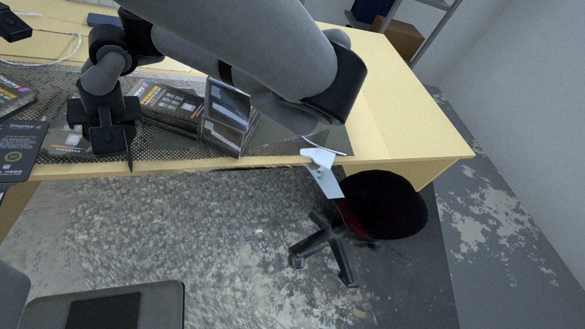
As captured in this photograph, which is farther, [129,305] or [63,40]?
[129,305]

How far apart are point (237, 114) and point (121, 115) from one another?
20.9cm

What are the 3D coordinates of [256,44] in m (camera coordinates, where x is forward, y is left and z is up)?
(0.175, 0.024, 0.080)

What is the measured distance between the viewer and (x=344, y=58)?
0.790ft

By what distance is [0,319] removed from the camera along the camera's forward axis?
26.7 cm

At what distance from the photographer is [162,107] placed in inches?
24.93

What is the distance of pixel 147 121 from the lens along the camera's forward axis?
0.65 metres

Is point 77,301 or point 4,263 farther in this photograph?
point 77,301

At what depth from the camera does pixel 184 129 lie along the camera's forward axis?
0.64 metres

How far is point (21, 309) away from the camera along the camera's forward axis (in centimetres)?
29.9

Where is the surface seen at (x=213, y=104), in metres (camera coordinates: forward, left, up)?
(0.554, 0.167, 0.127)

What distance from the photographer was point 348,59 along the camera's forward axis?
242 millimetres

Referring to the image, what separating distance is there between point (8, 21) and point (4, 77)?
0.679ft

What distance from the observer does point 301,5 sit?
0.631 feet

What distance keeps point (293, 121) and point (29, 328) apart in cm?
110.4

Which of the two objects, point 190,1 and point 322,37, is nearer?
point 190,1

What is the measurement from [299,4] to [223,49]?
66 millimetres

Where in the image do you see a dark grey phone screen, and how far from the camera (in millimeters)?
[5,187], 475 millimeters
